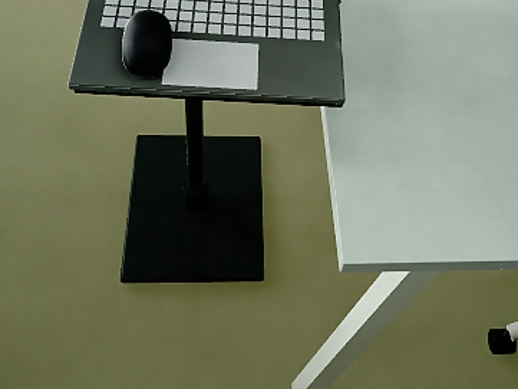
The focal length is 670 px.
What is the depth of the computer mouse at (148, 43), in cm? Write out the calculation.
Real size ≈ 5.6 cm
Opposite edges: (122, 43), (171, 43)
Apparent size = 171 − 122 = 49 px
Depth = focal length × real size ÷ apparent size = 670 × 5.6 ÷ 49 = 76.6 cm
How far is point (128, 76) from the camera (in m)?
0.78
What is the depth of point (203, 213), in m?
1.60
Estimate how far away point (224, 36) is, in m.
0.83
